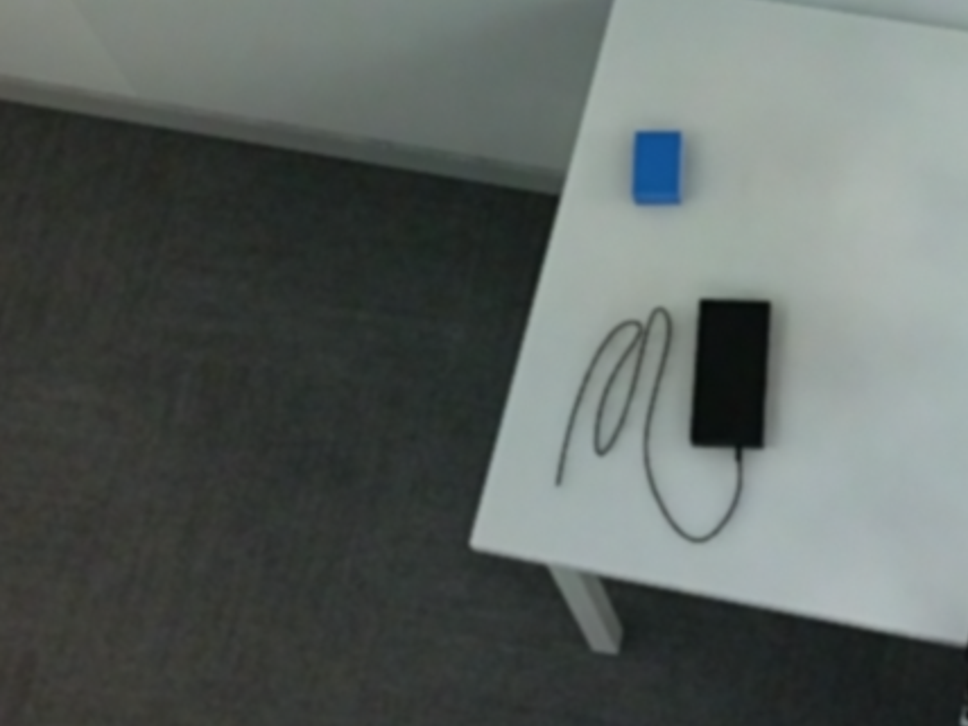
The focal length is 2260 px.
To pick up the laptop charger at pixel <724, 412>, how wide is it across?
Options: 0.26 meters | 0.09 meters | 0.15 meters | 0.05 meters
0.09 meters
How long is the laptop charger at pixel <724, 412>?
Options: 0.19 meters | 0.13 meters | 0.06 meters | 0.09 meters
0.19 meters
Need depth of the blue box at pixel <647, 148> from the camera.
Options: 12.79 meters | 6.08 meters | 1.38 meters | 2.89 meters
2.89 meters
